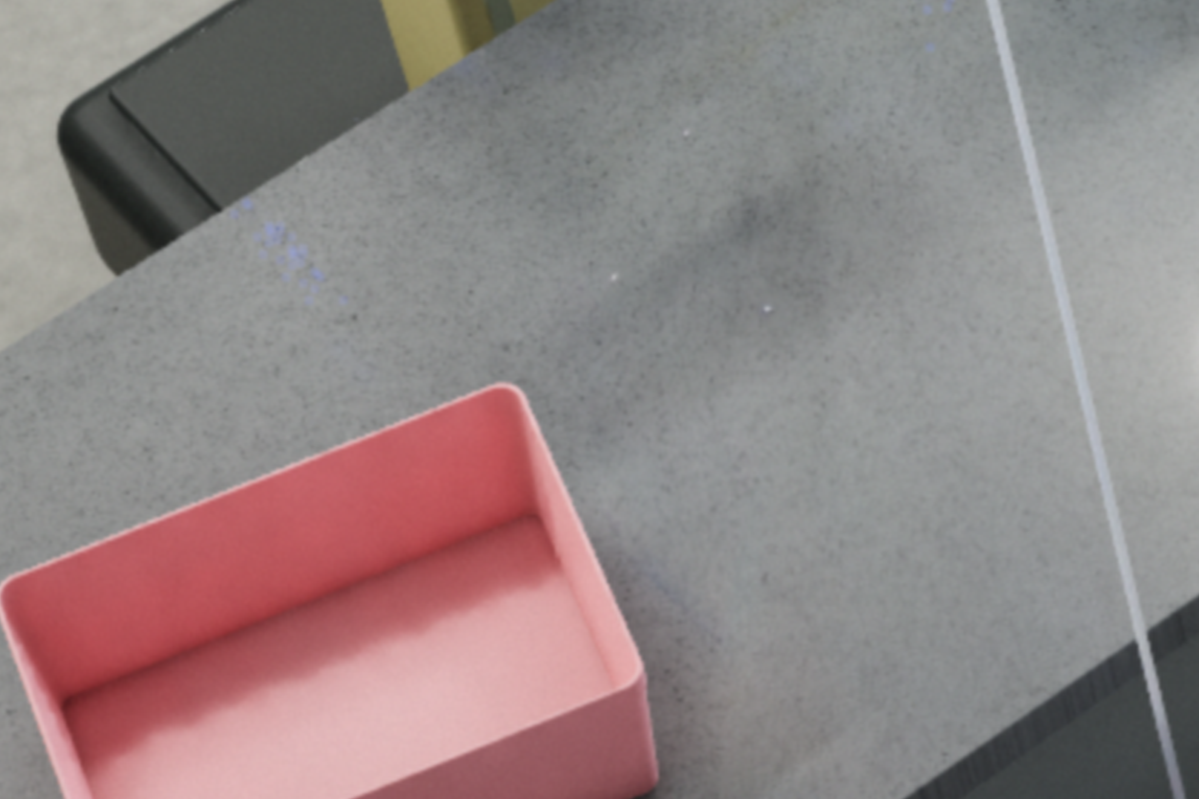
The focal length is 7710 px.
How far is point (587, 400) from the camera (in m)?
4.394
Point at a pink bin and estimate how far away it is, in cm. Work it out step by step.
Pixel: (438, 576)
Endpoints: (63, 790), (603, 576)
Span in pixels = sqrt((603 - 63)^2 + (790 - 576)^2) = 581 px
True span: about 31.5 cm
Depth = focal length * true span / span in pixels = 7710 * 31.5 / 581 = 418.0 cm
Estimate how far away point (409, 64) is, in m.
5.241
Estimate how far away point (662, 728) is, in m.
4.217
